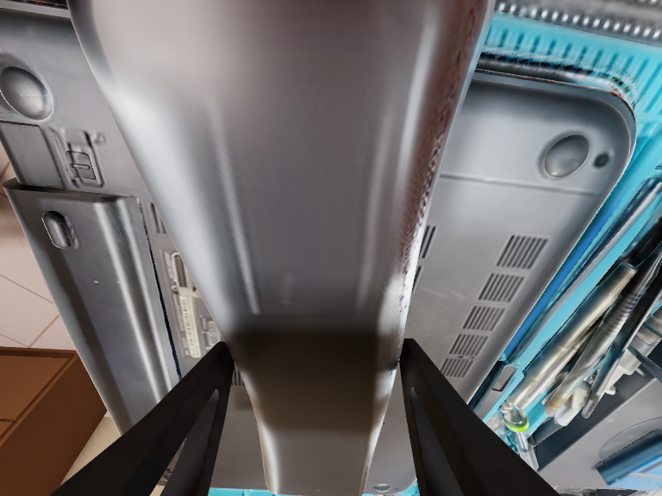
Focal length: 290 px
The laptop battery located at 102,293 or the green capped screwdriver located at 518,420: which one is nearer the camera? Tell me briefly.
The laptop battery, it seems.
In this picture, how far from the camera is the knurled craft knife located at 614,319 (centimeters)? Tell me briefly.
16.5 cm or so.
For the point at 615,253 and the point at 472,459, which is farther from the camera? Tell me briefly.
Looks like the point at 615,253.
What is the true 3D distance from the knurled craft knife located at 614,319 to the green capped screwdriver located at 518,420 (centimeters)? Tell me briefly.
~10.5 cm
